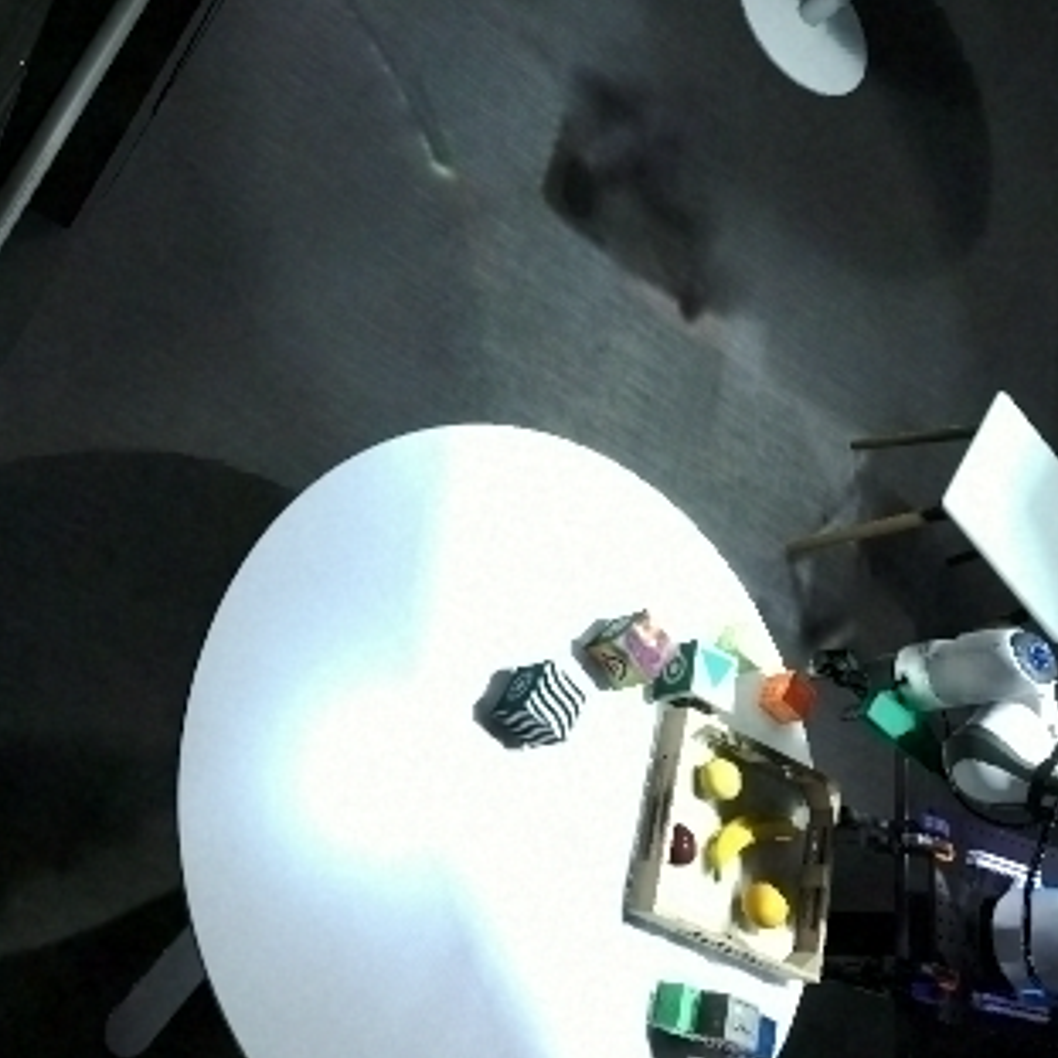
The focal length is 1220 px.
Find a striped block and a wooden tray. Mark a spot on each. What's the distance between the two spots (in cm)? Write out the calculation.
Striped block: pixel (532, 716), depth ≈ 152.7 cm
Wooden tray: pixel (682, 753), depth ≈ 165.6 cm
Gap in the image plane ≈ 23.1 cm
Depth gap = 165.6 - 152.7 = 12.9 cm
Distance = √(gap in the image plane² + depth gap²) = √(23.1² + 12.9²) = 26.5 cm
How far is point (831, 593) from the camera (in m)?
3.046
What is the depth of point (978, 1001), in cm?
179.9
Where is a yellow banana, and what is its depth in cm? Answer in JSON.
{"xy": [750, 824], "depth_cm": 169.0}
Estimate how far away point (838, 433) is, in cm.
324.7
